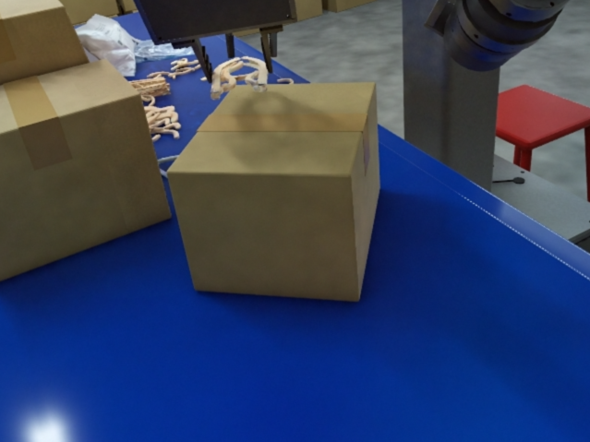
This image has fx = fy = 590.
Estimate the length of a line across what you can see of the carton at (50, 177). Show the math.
Actual span ≈ 26.9 cm
Opposite edges: (23, 78), (71, 254)
Apparent span = √((71 - 23)² + (254 - 78)²) = 182 px
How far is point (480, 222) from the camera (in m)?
0.788
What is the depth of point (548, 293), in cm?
66.1
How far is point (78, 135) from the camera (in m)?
0.760
